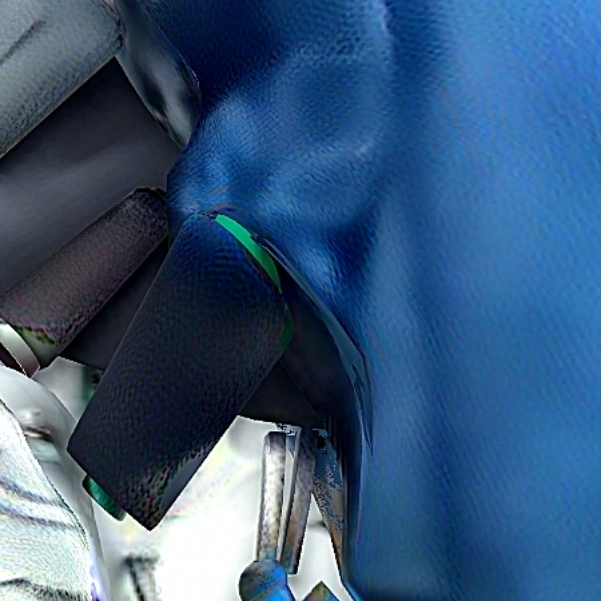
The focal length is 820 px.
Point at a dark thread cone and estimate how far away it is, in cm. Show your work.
Pixel: (82, 278)
Edges: (57, 251), (108, 301)
Span in pixels = √((108 - 57)² + (301 - 251)²) = 71 px
Real span ≈ 2.9 cm
Depth = focal length · real span / span in pixels = 820 · 2.9 / 71 = 33.5 cm
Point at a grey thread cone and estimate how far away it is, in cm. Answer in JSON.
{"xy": [56, 31], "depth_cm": 36.1}
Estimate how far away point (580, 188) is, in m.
0.237
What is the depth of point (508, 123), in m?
0.247
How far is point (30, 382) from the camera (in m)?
0.306
